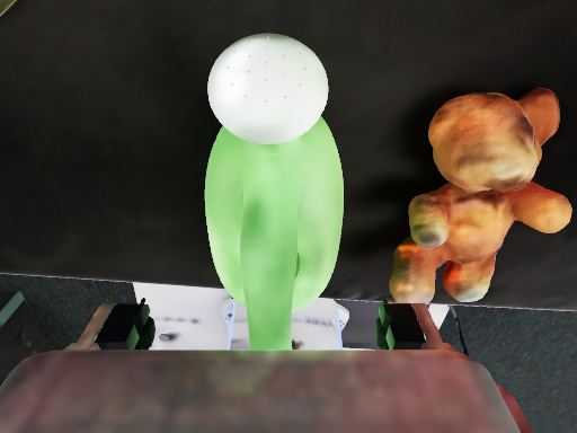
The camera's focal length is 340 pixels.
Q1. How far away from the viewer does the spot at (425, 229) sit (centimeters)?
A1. Approximately 18.6 centimeters.

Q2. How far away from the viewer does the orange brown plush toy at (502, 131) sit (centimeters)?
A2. Approximately 16.2 centimeters.

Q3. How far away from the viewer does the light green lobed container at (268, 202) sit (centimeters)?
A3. Approximately 11.5 centimeters.

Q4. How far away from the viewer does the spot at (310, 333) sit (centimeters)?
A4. Approximately 40.4 centimeters.

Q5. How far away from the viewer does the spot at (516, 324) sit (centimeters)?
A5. Approximately 116.7 centimeters.

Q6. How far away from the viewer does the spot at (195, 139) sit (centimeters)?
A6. Approximately 20.9 centimeters.

